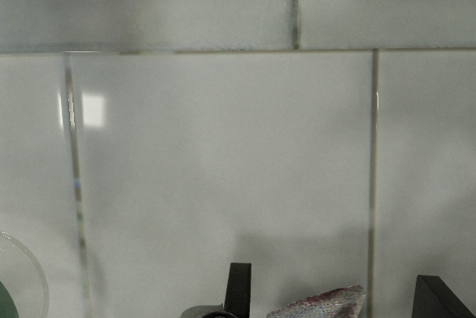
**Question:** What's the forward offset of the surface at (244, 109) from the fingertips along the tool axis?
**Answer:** ~0.021 metres

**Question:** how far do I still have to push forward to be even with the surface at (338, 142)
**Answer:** ~0.020 metres

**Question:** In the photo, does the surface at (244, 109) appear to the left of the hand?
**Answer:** yep

